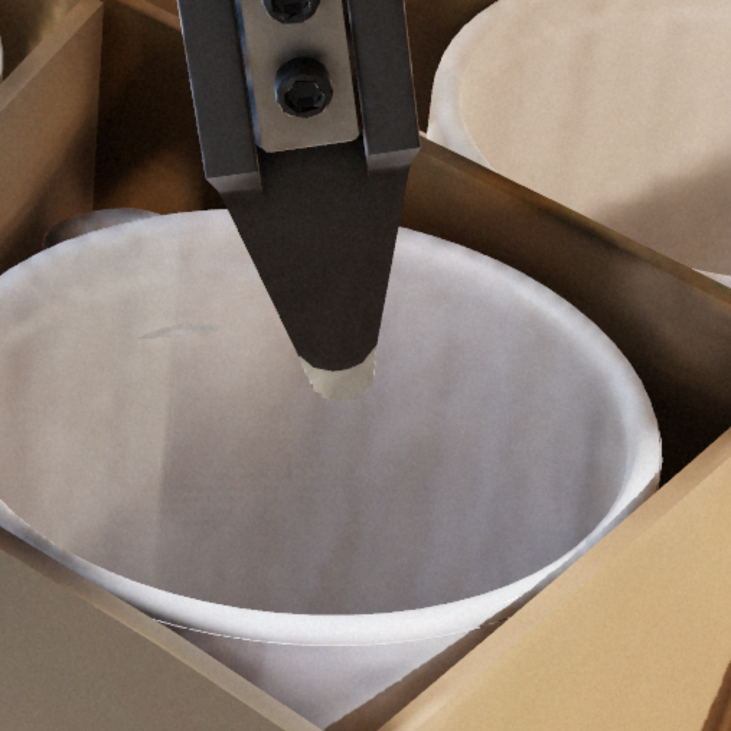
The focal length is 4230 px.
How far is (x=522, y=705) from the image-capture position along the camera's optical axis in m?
0.447

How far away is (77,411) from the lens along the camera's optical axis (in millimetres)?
517

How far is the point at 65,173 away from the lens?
54.5cm

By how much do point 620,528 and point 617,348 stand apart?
4.5cm

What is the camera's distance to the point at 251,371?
0.525 m

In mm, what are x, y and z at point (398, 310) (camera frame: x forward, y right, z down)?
(517, 4, -7)

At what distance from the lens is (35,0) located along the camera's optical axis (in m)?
0.552

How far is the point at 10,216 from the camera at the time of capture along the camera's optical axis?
0.531 m

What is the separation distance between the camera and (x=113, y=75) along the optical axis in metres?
0.545

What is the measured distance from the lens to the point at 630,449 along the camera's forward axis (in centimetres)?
48.1

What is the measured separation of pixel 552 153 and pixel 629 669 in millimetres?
131

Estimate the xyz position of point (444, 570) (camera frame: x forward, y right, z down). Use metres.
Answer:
(0.533, 0.010, 0.026)

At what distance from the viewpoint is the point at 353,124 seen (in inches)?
15.35

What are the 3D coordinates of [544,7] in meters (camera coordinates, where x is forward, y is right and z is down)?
(0.567, 0.024, -0.048)
